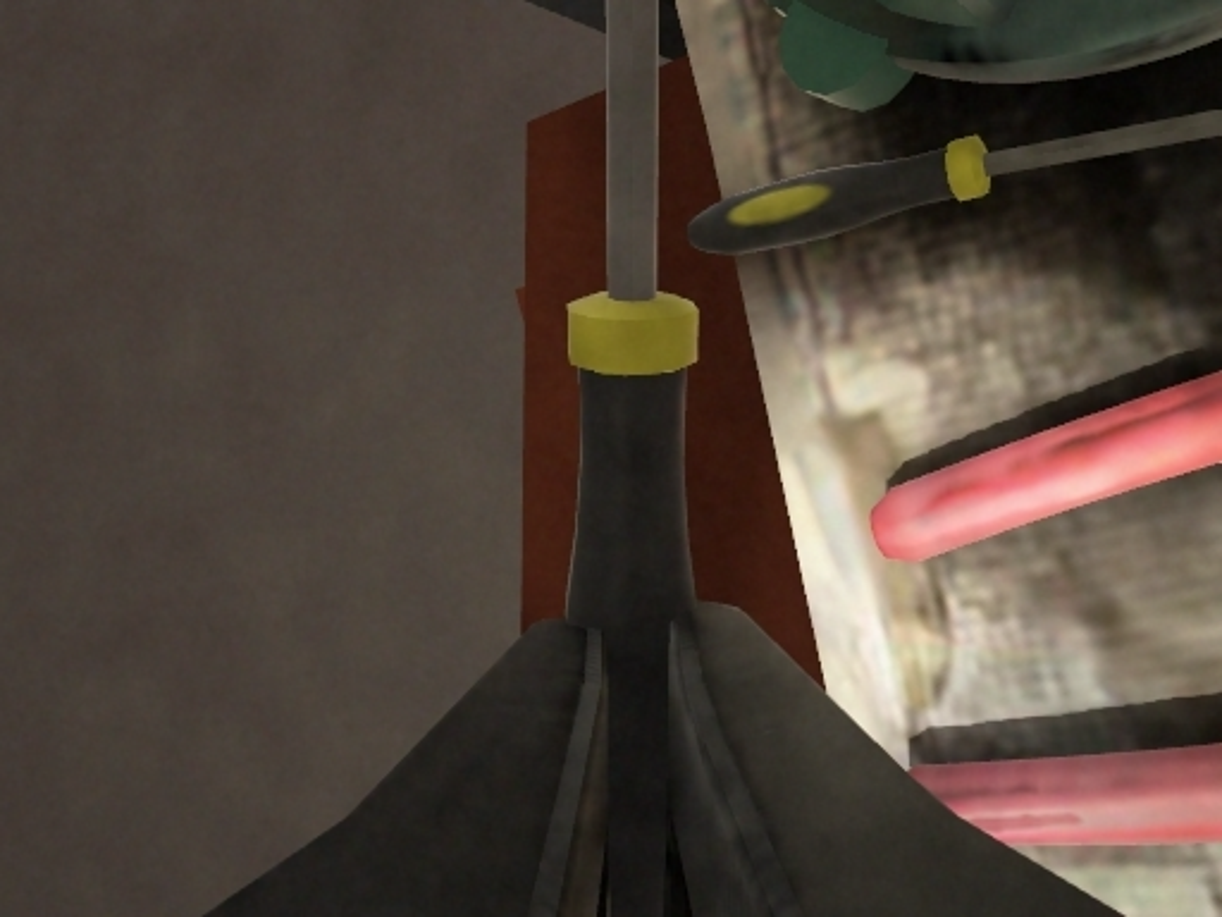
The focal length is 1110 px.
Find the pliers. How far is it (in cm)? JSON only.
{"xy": [1151, 447], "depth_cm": 13.2}
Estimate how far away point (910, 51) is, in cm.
13.9
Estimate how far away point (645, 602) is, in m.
0.070
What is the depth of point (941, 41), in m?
0.136
